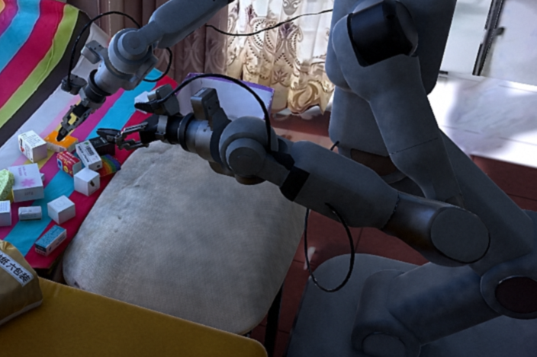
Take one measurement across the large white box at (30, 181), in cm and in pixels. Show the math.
Actual span ≈ 6.3 cm
Edges: (13, 184), (41, 180)
Apparent span = √((41 − 13)² + (184 − 180)²) = 28 px
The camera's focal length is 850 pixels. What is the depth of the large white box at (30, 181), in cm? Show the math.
Depth = focal length × actual span / apparent span = 850 × 6.3 / 28 = 191.2 cm
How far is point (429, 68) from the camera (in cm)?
146.8
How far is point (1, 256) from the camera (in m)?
1.584
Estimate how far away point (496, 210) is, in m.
1.694
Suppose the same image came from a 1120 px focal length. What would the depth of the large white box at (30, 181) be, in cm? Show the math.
Depth = focal length × actual span / apparent span = 1120 × 6.3 / 28 = 252.0 cm
